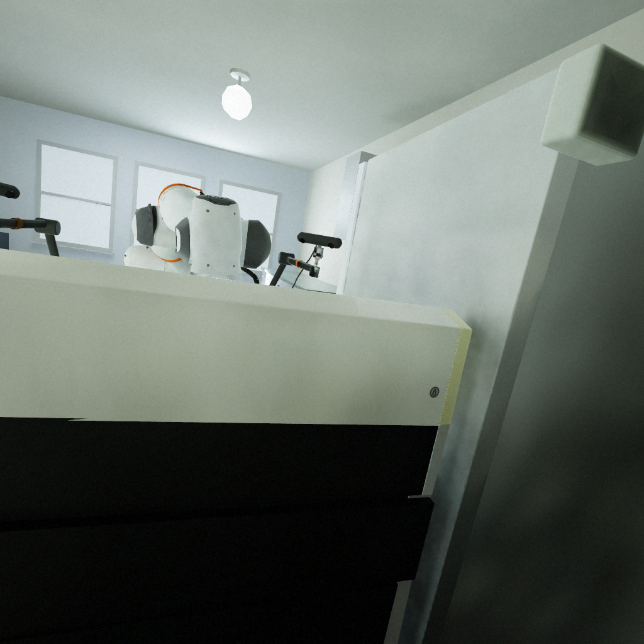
Question: how about the surface at (163, 417), is it farther than 26cm from the camera
(yes/no)
Answer: Yes.

Question: how about the surface at (2, 372), is it farther than 69cm from the camera
(yes/no)
Answer: No.

Question: how about the surface at (399, 452), is it farther than 100cm from the camera
(yes/no)
Answer: No.

Question: how about the surface at (133, 628), is it farther than 100cm from the camera
(yes/no)
Answer: No.

Question: how about the surface at (230, 377), is it farther than 30cm from the camera
(yes/no)
Answer: Yes.

Question: how about the surface at (642, 610), is it farther than 36cm from the camera
(yes/no)
Answer: Yes.

Question: What's the depth of the surface at (157, 577) in this frame, in centimeters? Digits only.
Answer: 45.5

Question: How much is the distance from the surface at (133, 628) to the surface at (163, 417), in centimeters? Digits only.
Answer: 28.7

